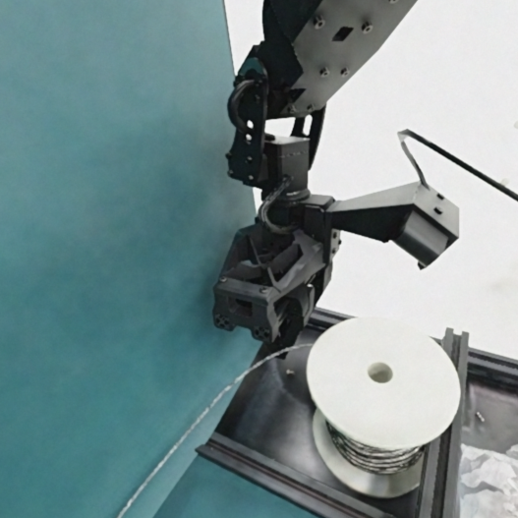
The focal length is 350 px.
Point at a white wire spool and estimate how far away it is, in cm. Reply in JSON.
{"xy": [362, 364], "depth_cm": 24.2}
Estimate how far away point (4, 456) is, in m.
0.17
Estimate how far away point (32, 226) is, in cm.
16.0
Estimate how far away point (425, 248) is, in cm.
18.3
